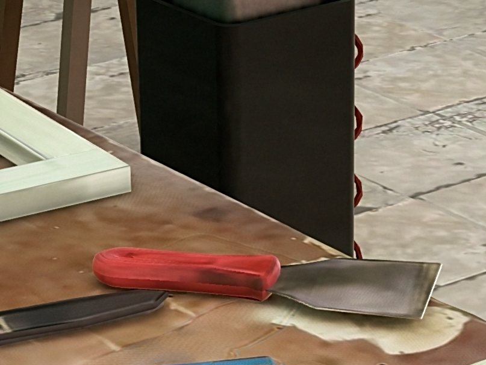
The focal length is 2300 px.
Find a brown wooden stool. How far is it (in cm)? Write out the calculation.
Location: (75, 67)
Endpoints: (59, 61), (87, 63)
Span in the image = sqrt((87 - 59)^2 + (63 - 61)^2) = 28 px
Real span: about 4.1 cm
Distance = focal length * real span / span in the image = 2300 * 4.1 / 28 = 336.8 cm
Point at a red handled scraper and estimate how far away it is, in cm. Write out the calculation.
Location: (325, 279)
Endpoints: (94, 274), (432, 291)
Span in the image = sqrt((432 - 94)^2 + (291 - 274)^2) = 338 px
Real span: about 20.3 cm
Distance = focal length * real span / span in the image = 2300 * 20.3 / 338 = 138.1 cm
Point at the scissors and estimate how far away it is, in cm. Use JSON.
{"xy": [31, 320], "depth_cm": 132.3}
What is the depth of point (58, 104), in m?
3.44
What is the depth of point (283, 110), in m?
2.13
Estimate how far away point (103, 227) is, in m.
1.47
